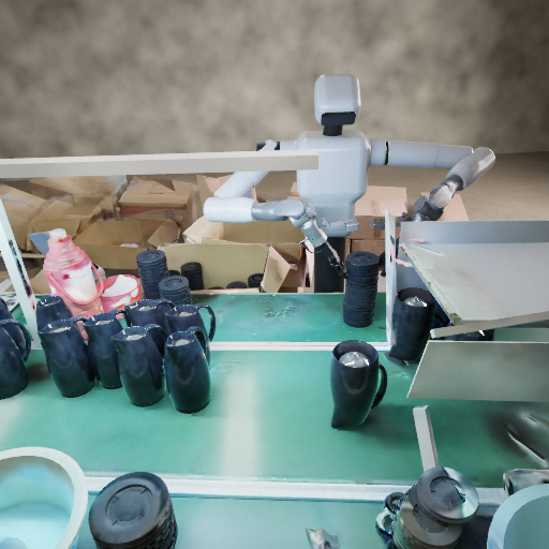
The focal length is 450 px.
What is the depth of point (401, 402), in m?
1.284
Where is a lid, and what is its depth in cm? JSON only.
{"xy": [362, 257], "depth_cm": 154.6}
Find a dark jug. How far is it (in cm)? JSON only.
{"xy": [352, 406], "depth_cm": 113.7}
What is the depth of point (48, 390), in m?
1.392
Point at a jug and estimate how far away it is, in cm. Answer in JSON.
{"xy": [75, 377], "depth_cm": 132.4}
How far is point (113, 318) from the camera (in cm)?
134.5
